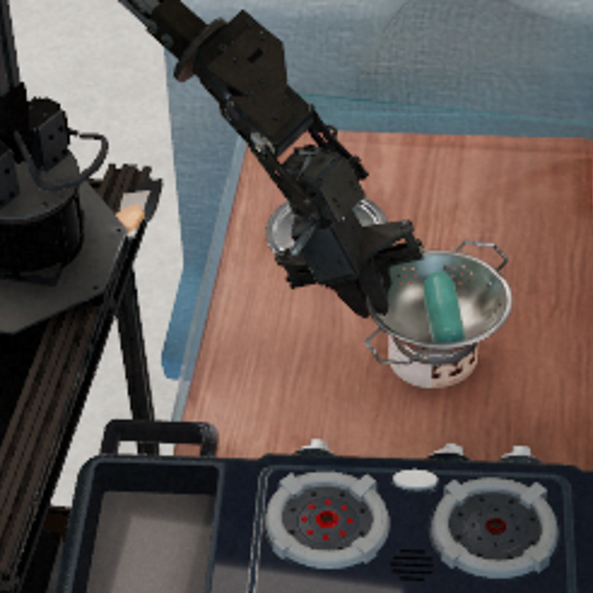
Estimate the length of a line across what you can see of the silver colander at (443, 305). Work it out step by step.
Actual size ~ 9.9 cm
Edge pixels: (378, 326), (508, 286)
Size in the image = sqrt((508 - 378)**2 + (326 - 286)**2) = 136 px
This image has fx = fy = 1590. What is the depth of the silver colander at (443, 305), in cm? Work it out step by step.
Depth = focal length * actual size / size in the image = 1590 * 9.9 / 136 = 115.7 cm
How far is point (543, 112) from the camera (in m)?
1.442
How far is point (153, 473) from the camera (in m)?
1.138
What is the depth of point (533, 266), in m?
1.264
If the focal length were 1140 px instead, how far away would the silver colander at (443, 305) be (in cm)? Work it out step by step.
Depth = focal length * actual size / size in the image = 1140 * 9.9 / 136 = 83.0 cm
